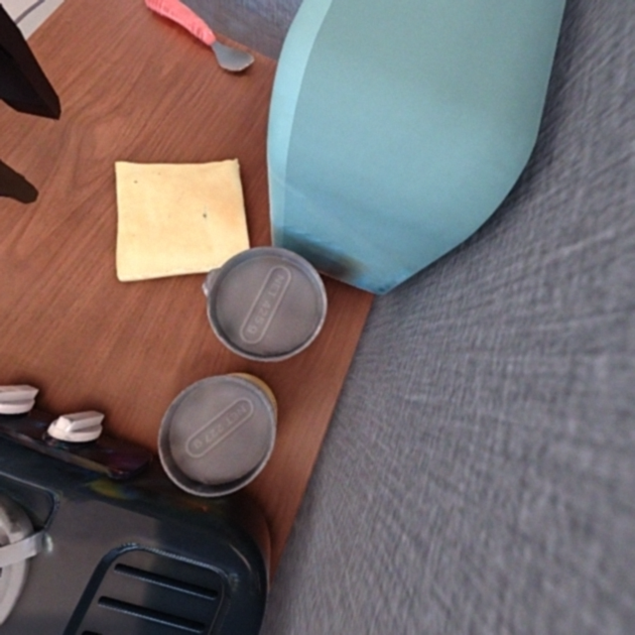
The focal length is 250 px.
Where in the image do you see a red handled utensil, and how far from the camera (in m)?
(234,63), 0.260 m

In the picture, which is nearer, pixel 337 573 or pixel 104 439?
pixel 337 573

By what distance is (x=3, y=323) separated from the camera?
0.19 m

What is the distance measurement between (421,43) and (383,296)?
168 millimetres

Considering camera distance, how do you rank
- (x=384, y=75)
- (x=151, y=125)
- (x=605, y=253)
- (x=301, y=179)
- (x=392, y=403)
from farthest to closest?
(x=151, y=125), (x=392, y=403), (x=301, y=179), (x=384, y=75), (x=605, y=253)

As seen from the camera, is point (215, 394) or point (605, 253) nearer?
point (605, 253)

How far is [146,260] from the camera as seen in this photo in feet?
0.66

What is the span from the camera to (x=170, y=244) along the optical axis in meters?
0.21

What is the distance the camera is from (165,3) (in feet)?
0.80

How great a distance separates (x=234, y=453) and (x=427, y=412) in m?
0.12

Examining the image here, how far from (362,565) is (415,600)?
0.123 feet

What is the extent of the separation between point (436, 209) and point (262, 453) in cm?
16.1

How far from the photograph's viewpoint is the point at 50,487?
13.8 centimetres

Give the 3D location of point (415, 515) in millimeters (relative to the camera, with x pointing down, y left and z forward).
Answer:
(70, -35, 88)

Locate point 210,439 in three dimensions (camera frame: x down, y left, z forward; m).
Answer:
(0.073, 0.064, 0.149)

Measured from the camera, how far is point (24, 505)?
0.453ft

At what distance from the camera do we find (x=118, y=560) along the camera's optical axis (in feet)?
0.46

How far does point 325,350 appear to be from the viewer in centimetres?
21.9
